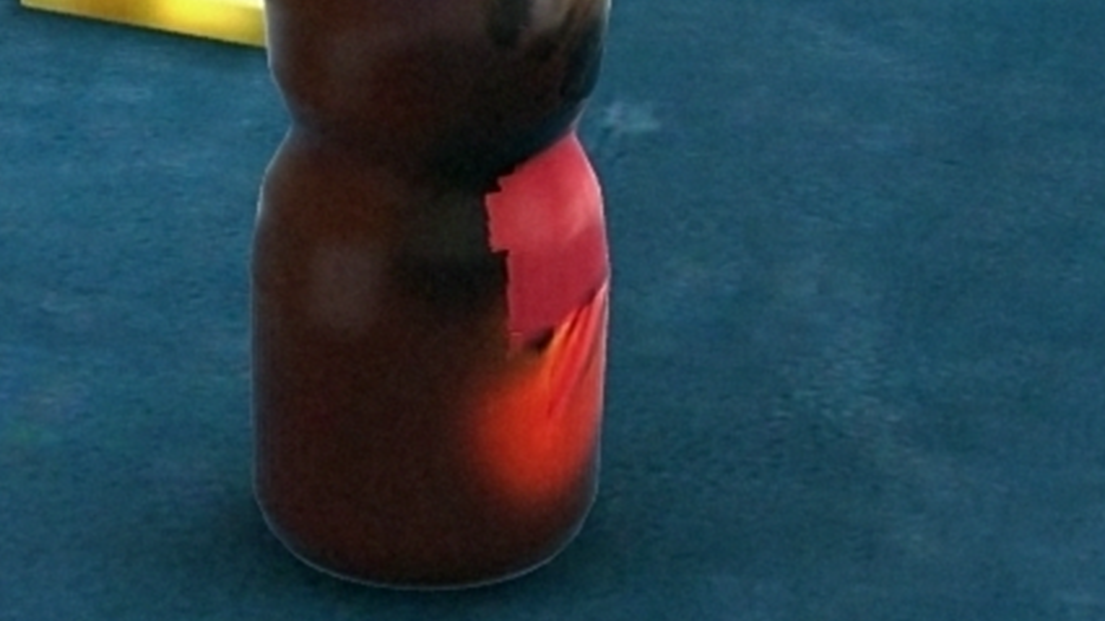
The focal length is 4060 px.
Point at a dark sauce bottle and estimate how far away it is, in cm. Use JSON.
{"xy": [404, 102], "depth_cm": 57.9}
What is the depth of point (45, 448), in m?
0.661
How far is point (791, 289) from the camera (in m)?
0.725
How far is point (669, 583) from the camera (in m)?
0.623
